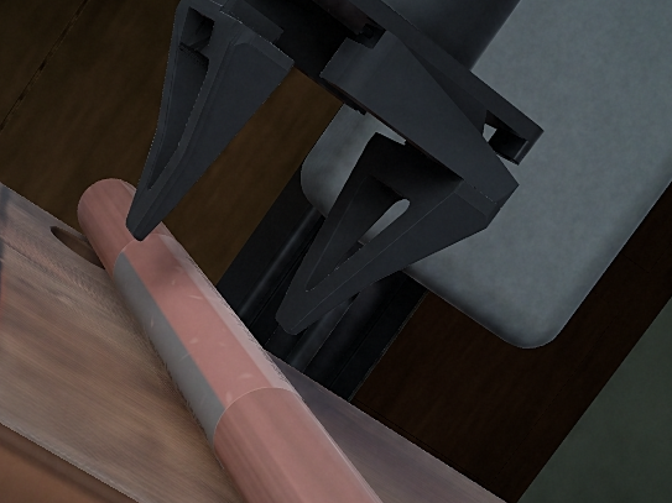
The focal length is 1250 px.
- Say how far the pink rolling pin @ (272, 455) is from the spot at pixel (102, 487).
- Around 54 mm
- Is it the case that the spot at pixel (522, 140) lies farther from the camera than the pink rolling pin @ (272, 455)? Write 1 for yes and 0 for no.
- 1
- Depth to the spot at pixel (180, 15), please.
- Around 402 mm
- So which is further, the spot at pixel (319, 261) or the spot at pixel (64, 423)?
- The spot at pixel (319, 261)
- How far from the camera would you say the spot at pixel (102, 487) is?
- Around 278 mm
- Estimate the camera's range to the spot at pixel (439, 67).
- Around 378 mm
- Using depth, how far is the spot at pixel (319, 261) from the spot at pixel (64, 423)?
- Around 149 mm
